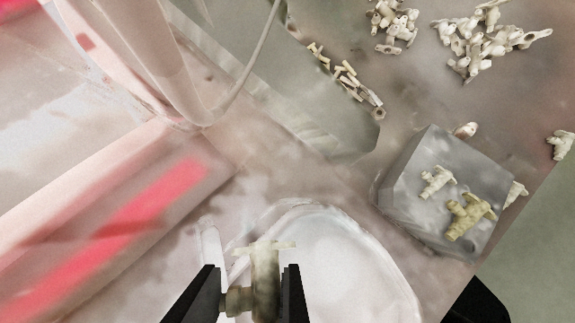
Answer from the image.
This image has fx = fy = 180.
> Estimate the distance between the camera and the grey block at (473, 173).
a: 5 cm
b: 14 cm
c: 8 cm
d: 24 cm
d
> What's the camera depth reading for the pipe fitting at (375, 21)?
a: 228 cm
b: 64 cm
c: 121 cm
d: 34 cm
d
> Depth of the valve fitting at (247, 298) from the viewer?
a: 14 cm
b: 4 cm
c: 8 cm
c
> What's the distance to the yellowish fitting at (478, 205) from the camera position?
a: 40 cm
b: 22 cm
b
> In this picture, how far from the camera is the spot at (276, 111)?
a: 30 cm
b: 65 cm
a
